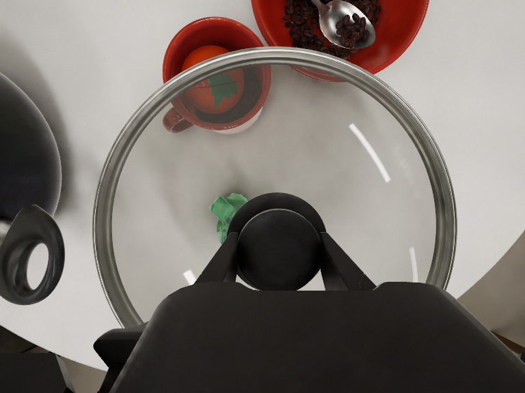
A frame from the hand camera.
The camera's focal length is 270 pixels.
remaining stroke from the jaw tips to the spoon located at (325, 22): 22.9 centimeters
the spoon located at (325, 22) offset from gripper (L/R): right 6.0 centimeters
